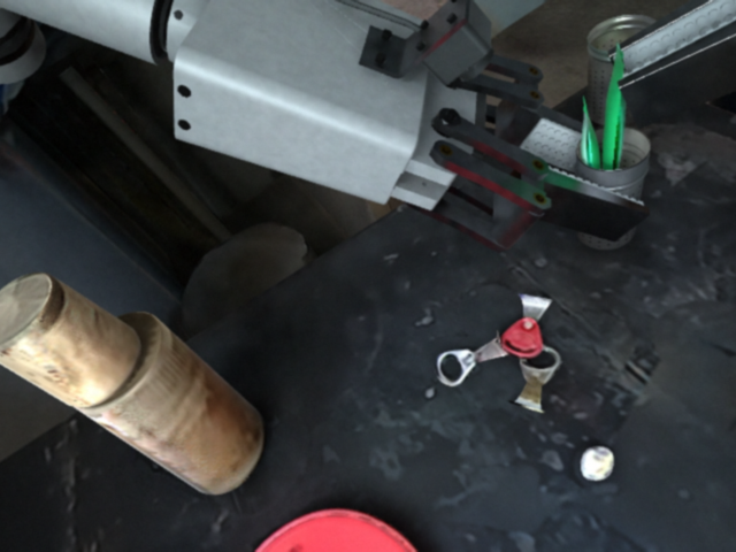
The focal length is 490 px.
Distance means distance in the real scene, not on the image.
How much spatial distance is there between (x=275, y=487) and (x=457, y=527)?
3.61 inches

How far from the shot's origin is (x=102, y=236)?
47.27 inches

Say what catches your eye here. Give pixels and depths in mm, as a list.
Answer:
- small white bead [593,462]: 205 mm
- green plastic tube [612,114]: 211 mm
- light brown cylinder [98,361]: 175 mm

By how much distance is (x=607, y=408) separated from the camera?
0.722ft

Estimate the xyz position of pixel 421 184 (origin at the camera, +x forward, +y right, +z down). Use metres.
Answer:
(0.216, 0.024, -0.040)

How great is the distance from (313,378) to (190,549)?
4.00 inches

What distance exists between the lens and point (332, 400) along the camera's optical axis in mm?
265

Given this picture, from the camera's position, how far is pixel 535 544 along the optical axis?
198 mm

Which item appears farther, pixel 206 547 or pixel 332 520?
pixel 206 547

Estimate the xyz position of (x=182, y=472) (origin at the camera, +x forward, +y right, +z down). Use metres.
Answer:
(0.229, -0.087, 0.092)

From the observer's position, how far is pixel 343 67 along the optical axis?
19.9 centimetres

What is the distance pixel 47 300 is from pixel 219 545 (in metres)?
0.149

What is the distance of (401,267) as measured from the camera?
30.5 centimetres

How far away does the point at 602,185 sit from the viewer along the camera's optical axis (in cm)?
23.1

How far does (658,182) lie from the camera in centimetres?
28.3

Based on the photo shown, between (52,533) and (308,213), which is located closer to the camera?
(52,533)

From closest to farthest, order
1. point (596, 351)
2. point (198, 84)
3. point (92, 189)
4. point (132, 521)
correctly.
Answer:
1. point (198, 84)
2. point (596, 351)
3. point (132, 521)
4. point (92, 189)

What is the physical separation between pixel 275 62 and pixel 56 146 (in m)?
1.434
